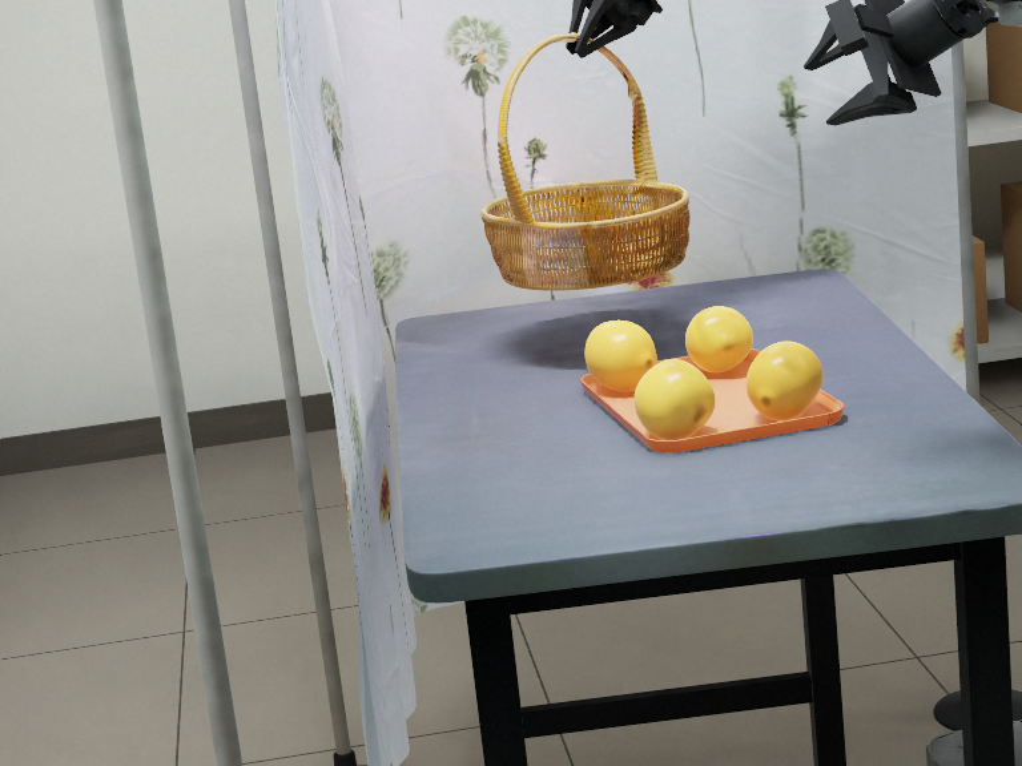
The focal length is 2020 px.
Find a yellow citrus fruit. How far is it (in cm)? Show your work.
Position in the image: (606, 355)
Edge pixels: (597, 381), (640, 327)
Apparent span = √((640 - 597)² + (381 - 327)²) = 69 px
Actual span ≈ 7.7 cm
Distance from the camera = focal length × actual span / apparent span = 2020 × 7.7 / 69 = 225.4 cm
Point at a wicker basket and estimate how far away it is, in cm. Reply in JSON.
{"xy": [596, 253], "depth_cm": 229.7}
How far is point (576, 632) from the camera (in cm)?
352.2
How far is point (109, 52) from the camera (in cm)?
153.4
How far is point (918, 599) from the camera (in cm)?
350.1
